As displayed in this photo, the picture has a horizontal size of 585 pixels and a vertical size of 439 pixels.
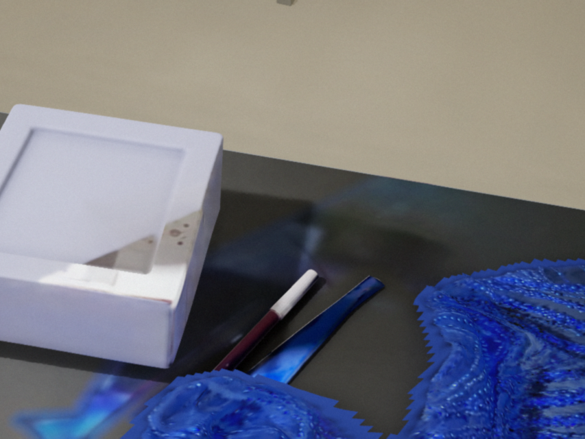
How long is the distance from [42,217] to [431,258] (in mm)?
292

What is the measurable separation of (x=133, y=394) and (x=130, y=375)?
17 mm

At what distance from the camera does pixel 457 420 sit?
0.908 meters

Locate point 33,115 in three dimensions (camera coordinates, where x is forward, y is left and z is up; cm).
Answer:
(102.7, 18.8, 7.6)

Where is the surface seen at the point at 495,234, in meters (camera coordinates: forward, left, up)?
(1.071, -0.155, -0.012)

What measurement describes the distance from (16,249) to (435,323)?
0.287 metres

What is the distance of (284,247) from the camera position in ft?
3.495

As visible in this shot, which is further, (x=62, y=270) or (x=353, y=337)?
(x=353, y=337)

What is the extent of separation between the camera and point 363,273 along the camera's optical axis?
104.4 cm

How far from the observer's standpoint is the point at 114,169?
994mm

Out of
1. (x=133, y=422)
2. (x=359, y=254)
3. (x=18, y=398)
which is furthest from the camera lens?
(x=359, y=254)

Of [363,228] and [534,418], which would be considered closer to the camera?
[534,418]

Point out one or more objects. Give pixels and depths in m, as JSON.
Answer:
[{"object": "dark red pen", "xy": [240, 354], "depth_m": 0.976}, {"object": "white square box", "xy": [101, 228], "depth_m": 0.950}, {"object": "glossy blue strip", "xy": [287, 358], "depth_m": 0.982}]

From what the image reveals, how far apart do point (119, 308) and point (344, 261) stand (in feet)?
0.685

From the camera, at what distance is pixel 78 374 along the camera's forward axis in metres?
0.978

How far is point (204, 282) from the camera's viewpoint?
1040 millimetres

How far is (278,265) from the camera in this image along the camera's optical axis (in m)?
1.051

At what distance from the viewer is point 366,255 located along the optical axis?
3.469 ft
